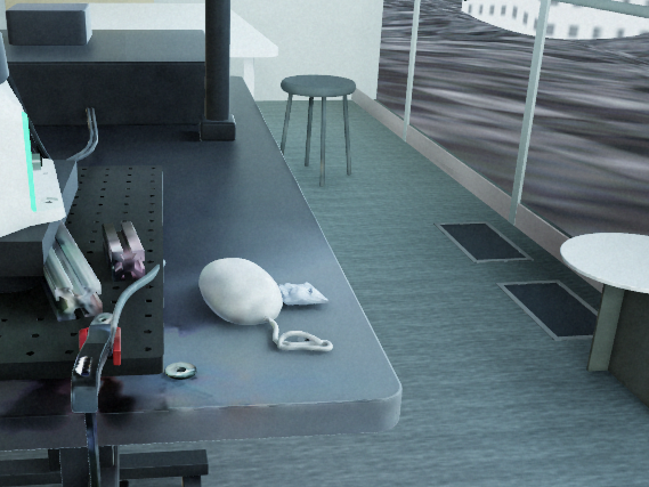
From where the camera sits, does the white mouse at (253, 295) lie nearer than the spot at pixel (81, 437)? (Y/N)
N.
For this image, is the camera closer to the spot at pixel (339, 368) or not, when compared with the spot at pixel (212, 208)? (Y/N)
Y.
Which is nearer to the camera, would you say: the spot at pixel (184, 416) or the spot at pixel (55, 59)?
spot at pixel (184, 416)
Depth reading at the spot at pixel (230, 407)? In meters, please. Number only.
0.506
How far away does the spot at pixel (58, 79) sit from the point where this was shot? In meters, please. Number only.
1.134
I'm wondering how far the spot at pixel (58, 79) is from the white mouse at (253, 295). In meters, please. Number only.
0.668
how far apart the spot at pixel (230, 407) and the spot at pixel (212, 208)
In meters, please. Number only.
0.380
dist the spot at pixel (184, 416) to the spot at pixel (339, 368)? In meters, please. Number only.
0.113
